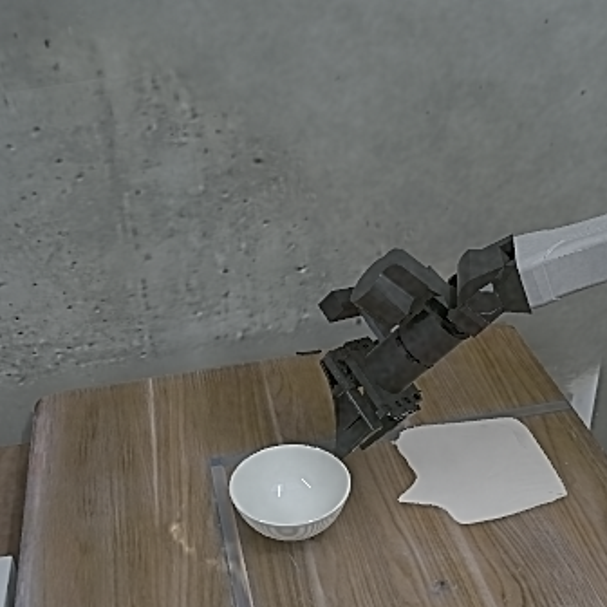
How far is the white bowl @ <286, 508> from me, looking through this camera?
The estimated depth of the white bowl @ <286, 508> from the camera is 41.8 in.
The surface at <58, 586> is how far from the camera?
Relative to the camera, the surface at <58, 586> sits at a depth of 38.5 in.
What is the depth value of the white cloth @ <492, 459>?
The depth of the white cloth @ <492, 459> is 44.5 in.
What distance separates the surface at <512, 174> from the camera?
The distance between the lens and the surface at <512, 174> is 51.2 in.
